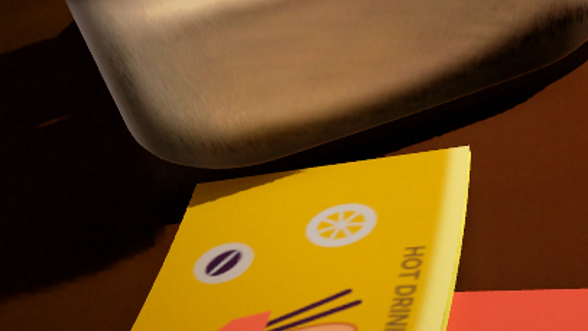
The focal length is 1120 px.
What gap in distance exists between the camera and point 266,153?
0.774 ft

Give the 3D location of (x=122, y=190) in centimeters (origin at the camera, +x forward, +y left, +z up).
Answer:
(25.0, 3.9, -0.6)

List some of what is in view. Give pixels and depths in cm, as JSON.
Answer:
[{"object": "white dish", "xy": [286, 41], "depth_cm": 22.0}]

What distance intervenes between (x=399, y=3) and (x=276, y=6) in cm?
2.5

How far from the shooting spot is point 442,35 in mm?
228

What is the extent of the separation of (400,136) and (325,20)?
3.4 cm

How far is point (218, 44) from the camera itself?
0.714ft

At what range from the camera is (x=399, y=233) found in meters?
0.208

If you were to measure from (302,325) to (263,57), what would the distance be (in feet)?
0.187

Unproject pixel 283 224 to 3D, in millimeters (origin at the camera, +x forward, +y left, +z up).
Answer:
(219, 2, -12)

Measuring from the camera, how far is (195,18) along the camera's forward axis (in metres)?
0.214

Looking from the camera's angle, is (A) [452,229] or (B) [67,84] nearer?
(A) [452,229]

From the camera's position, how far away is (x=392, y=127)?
0.243m

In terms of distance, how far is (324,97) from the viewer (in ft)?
0.755

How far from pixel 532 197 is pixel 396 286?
0.036 metres

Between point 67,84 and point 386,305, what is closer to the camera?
point 386,305

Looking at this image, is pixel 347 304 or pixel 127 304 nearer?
pixel 347 304

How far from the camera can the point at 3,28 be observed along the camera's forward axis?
1.099ft
